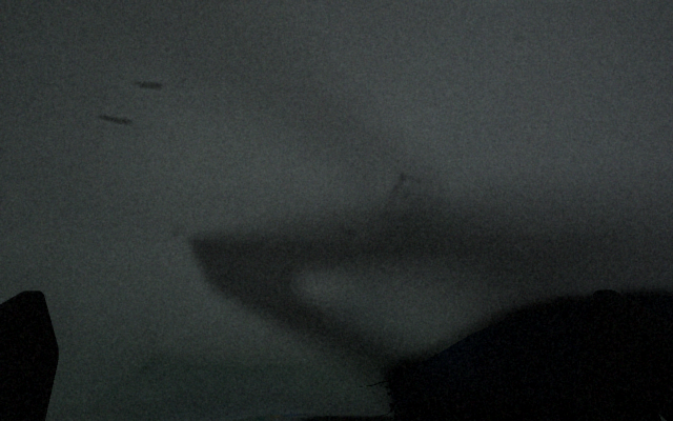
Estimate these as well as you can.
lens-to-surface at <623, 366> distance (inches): 4
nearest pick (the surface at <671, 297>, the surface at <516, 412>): surface at <671, 297>
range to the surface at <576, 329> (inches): 6
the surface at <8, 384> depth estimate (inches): 4
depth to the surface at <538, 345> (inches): 6
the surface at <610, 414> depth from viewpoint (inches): 4
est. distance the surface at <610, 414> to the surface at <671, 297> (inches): 2
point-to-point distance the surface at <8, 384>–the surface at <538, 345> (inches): 4
